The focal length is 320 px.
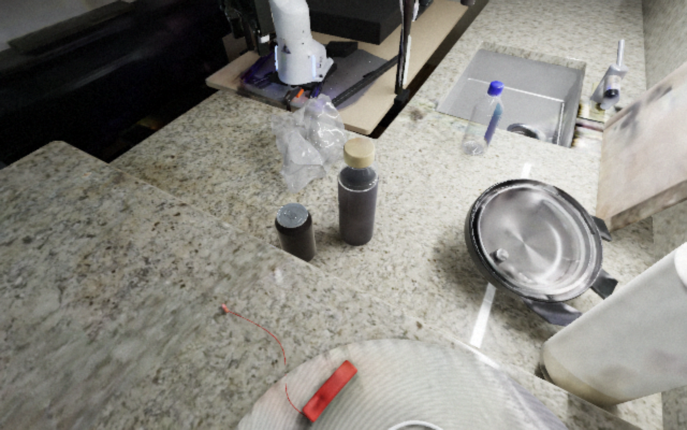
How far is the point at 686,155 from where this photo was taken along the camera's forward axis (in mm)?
581

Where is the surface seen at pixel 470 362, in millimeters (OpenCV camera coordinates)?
(159, 184, 402)

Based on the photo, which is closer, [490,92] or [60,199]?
[60,199]

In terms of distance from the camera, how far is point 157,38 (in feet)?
5.639

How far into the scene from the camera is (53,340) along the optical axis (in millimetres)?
430

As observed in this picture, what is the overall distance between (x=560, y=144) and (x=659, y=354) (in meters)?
0.940

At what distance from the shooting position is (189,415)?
37.4 cm

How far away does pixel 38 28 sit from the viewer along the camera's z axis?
1.596 meters

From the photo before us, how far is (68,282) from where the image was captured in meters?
0.485

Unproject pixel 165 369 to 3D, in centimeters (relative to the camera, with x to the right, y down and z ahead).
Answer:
(-22.4, 19.4, 40.6)

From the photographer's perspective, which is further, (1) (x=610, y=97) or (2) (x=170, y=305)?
(1) (x=610, y=97)

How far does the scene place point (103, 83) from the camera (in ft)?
5.034

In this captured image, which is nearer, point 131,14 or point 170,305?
point 170,305

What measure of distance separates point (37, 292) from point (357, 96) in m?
0.961

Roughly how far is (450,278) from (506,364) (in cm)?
21.7

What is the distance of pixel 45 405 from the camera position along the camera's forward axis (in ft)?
1.252

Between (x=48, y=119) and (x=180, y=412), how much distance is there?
1.618 meters
